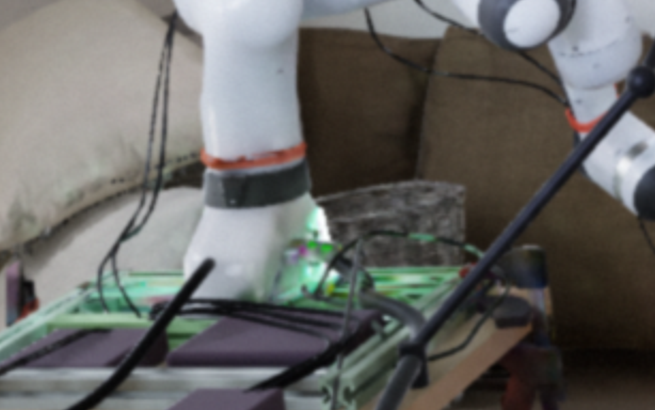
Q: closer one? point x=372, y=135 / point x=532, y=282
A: Point x=532, y=282 is in front.
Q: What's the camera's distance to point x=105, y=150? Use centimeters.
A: 442 cm from the camera.
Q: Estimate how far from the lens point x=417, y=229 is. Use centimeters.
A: It's about 422 cm away.
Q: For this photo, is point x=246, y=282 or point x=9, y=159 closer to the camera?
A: Point x=246, y=282, I think.
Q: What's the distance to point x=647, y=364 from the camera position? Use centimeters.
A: Around 442 cm.
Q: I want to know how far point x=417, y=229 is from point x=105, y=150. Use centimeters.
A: 47 cm
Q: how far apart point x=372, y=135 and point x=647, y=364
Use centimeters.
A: Approximately 54 cm.
